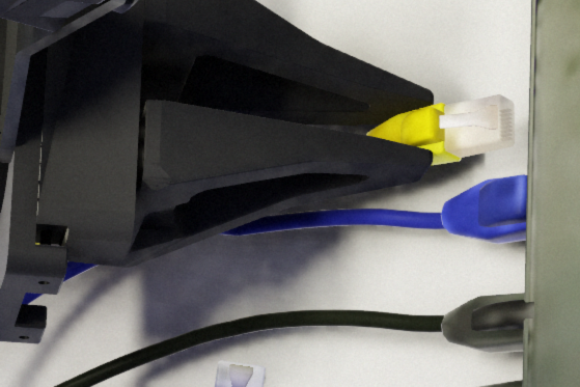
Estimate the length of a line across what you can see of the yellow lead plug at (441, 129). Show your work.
Physical size ≈ 1.5 cm
Edge pixels: (437, 103), (447, 162)
Size in pixels = √((447 − 437)² + (162 − 103)²) = 60 px
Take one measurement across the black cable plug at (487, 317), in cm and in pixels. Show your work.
Physical size ≈ 1.3 cm
Edge pixels: (486, 295), (490, 352)
Size in pixels = √((490 − 486)² + (352 − 295)²) = 57 px
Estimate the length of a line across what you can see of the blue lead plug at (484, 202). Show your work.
Physical size ≈ 1.4 cm
Edge pixels: (484, 181), (484, 241)
Size in pixels = 241 − 181 = 60 px
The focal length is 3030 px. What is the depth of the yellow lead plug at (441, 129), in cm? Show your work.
Distance = focal length × physical size ÷ size in pixels = 3030 × 1.5 ÷ 60 = 75.8 cm
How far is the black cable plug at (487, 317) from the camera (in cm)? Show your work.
Distance = focal length × physical size ÷ size in pixels = 3030 × 1.3 ÷ 57 = 69.1 cm
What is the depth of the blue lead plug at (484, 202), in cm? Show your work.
Distance = focal length × physical size ÷ size in pixels = 3030 × 1.4 ÷ 60 = 70.7 cm
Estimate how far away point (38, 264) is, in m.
0.669
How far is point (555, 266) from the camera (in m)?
0.690
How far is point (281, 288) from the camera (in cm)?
76.2
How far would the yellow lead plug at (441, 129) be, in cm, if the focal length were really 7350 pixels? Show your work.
Distance = focal length × physical size ÷ size in pixels = 7350 × 1.5 ÷ 60 = 183.8 cm
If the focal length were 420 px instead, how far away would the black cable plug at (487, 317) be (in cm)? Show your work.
Distance = focal length × physical size ÷ size in pixels = 420 × 1.3 ÷ 57 = 9.6 cm
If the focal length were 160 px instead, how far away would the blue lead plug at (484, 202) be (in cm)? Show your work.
Distance = focal length × physical size ÷ size in pixels = 160 × 1.4 ÷ 60 = 3.7 cm
